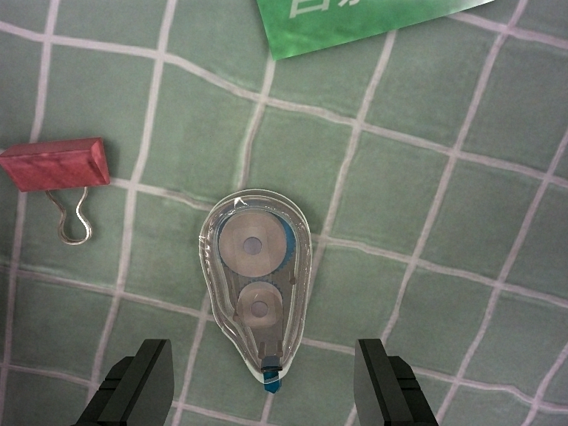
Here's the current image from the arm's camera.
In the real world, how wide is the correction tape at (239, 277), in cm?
About 3.9 cm.
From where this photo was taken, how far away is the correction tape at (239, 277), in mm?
It's roughly 170 mm from the lens.
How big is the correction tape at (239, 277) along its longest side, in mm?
around 78 mm
